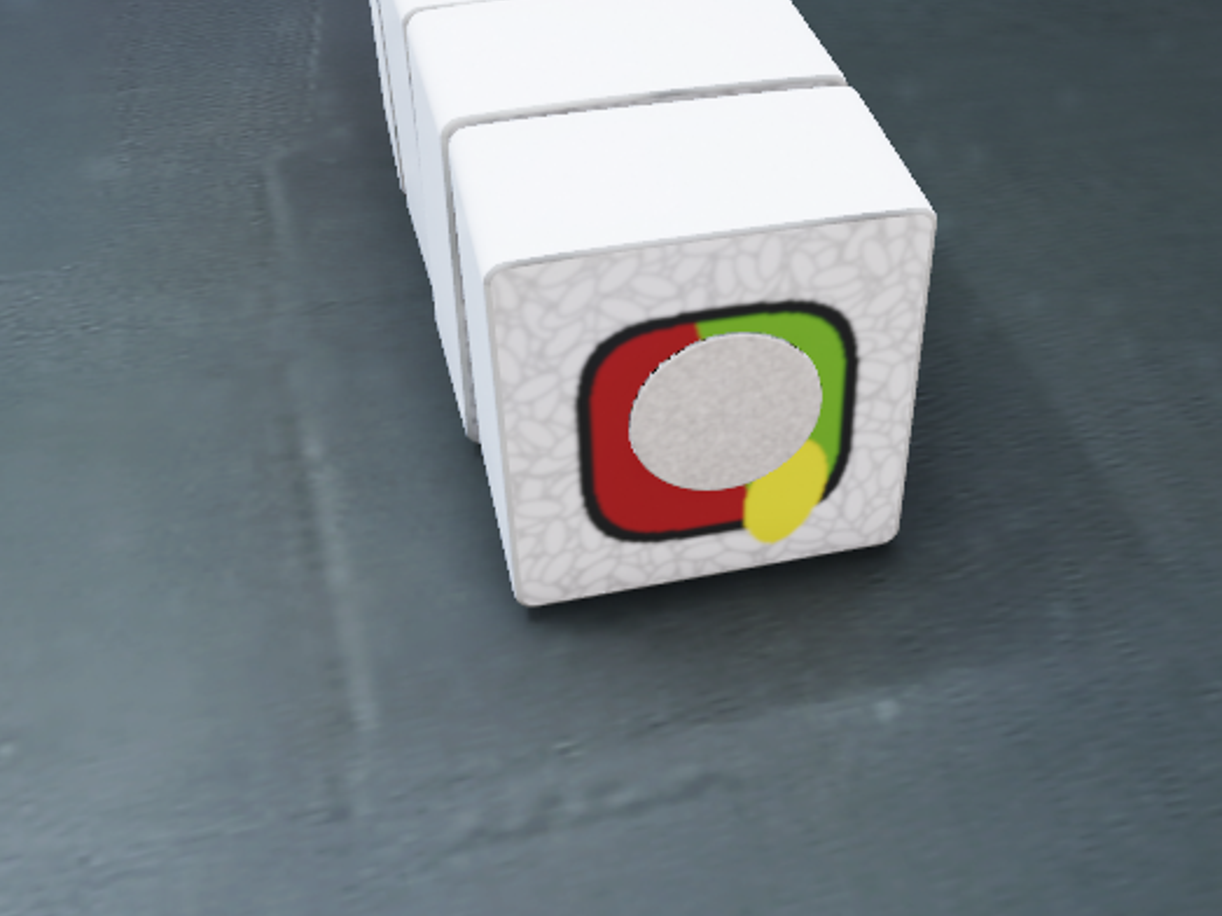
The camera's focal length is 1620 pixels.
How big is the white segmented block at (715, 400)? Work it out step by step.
True span ≈ 4.2 cm
Edge pixels: (682, 100), (734, 569)
Span in the image = √((734 − 682)² + (569 − 100)²) = 472 px
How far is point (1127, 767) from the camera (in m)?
0.14
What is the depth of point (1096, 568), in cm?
15.4
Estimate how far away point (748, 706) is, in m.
0.14
